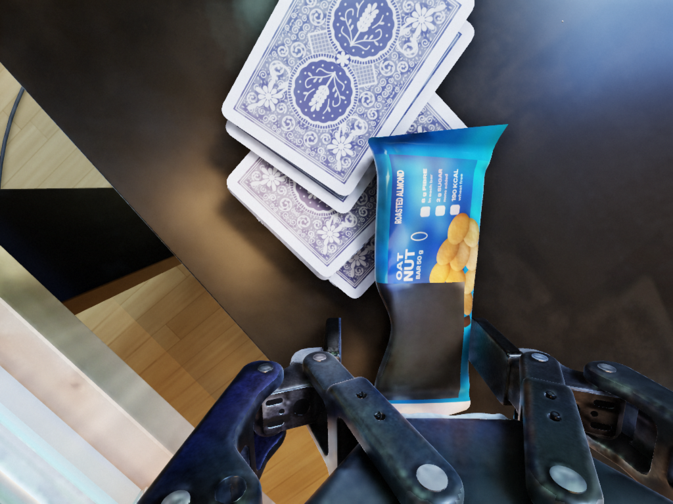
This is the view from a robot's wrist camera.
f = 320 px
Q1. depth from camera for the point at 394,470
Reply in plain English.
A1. From the lens, the point at 394,470 is about 6.4 cm away.

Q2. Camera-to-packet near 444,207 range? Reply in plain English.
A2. The camera sees the packet near 444,207 at a depth of 13.0 cm.

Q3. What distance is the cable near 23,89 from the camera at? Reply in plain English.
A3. The distance from the camera to the cable near 23,89 is 84.1 cm.

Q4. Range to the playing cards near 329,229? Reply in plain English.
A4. The playing cards near 329,229 lie at roughly 14.4 cm from the camera.

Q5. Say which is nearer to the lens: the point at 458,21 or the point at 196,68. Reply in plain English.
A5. Of the point at 458,21 and the point at 196,68, nearest the camera position is the point at 458,21.

